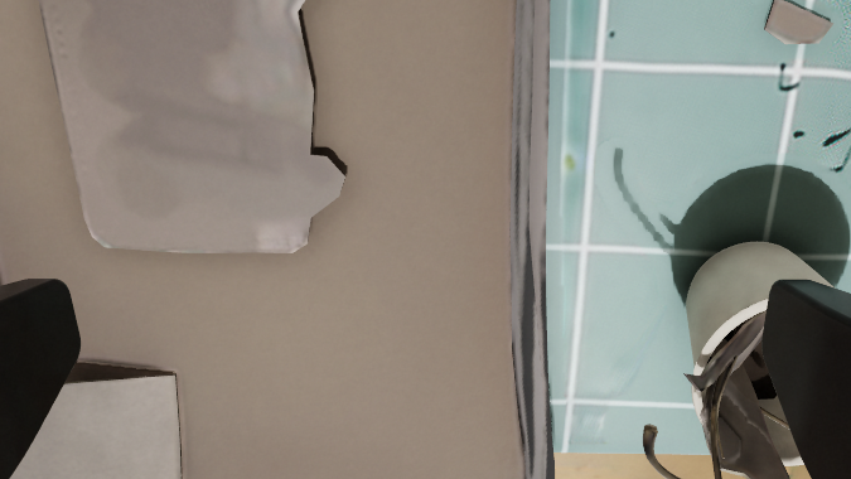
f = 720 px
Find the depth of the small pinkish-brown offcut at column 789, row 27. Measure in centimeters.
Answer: 19.6 centimeters
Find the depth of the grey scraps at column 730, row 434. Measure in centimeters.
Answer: 19.3 centimeters
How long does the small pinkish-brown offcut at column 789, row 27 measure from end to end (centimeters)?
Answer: 1.7 centimeters
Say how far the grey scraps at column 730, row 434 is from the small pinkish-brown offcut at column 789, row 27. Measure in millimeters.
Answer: 112 millimeters
